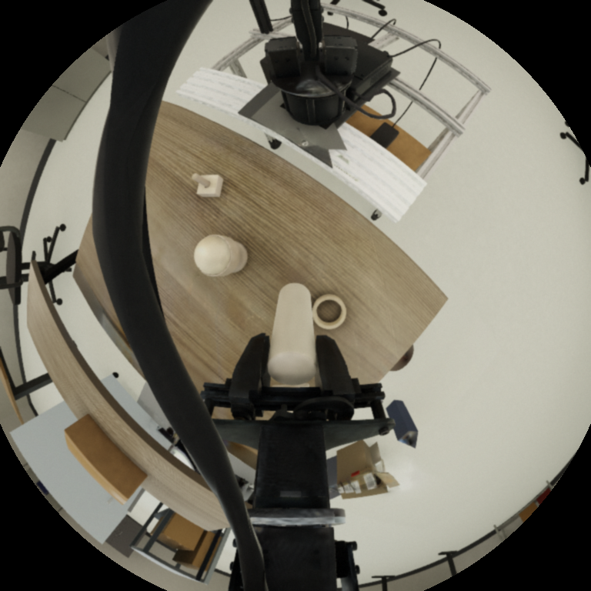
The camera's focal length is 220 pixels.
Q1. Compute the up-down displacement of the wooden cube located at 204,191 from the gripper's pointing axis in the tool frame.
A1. 102 mm up

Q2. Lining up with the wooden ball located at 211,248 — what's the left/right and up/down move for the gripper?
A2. 83 mm to the left; 45 mm up

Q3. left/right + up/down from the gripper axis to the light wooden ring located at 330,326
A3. 45 mm to the right; 57 mm down

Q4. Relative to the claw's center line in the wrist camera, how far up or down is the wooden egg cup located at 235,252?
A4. 32 mm up

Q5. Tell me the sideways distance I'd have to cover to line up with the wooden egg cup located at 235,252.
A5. 64 mm to the left

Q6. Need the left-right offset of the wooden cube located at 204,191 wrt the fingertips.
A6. 122 mm to the left

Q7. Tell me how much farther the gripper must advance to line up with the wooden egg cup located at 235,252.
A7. 117 mm

